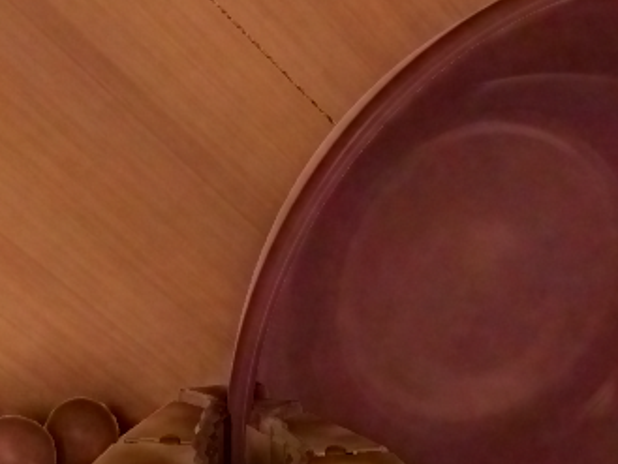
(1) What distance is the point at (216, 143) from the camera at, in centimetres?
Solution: It's about 26.9 centimeters away.
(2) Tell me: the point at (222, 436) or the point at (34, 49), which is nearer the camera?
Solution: Pretty sure it's the point at (222, 436).
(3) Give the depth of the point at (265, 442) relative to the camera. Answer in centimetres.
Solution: Approximately 18.5 centimeters.
